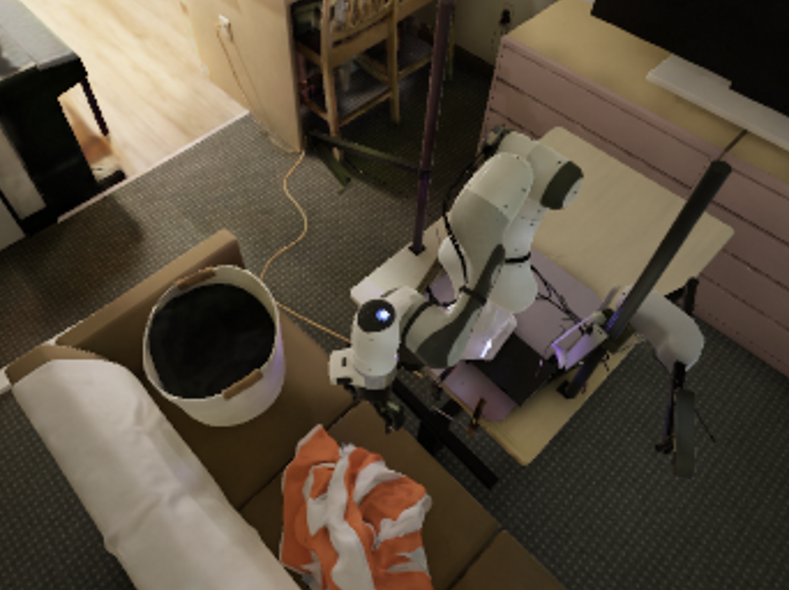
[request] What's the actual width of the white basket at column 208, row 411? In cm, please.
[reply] Approx. 40 centimeters
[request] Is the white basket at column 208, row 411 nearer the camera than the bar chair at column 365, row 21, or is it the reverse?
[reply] The white basket
